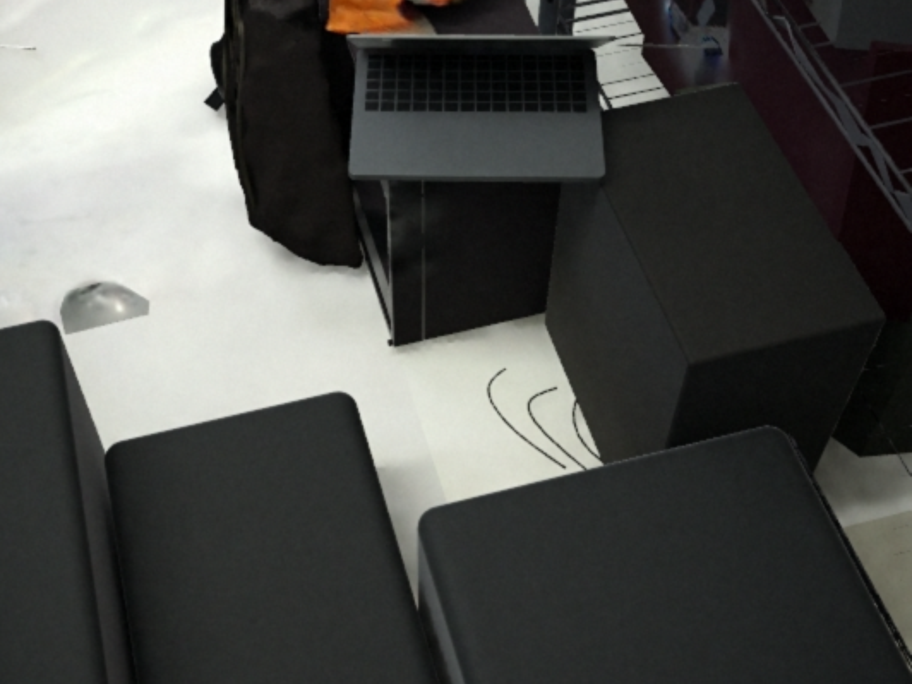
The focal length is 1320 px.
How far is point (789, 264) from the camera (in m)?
1.48
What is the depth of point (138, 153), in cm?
222.8
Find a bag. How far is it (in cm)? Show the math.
Pixel: (271, 177)
Opposite edges: (226, 121), (335, 101)
Size in the image = sqrt((335 - 226)^2 + (121 - 101)^2) = 111 px
Physical size ≈ 17.1 cm
Depth = focal length * physical size / size in the image = 1320 * 17.1 / 111 = 203.4 cm
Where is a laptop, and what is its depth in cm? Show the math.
Pixel: (431, 102)
Opposite edges: (353, 107), (599, 109)
Size in the image = sqrt((599 - 353)^2 + (109 - 107)^2) = 246 px
Physical size ≈ 30.4 cm
Depth = focal length * physical size / size in the image = 1320 * 30.4 / 246 = 163.1 cm
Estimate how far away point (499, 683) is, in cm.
132.8
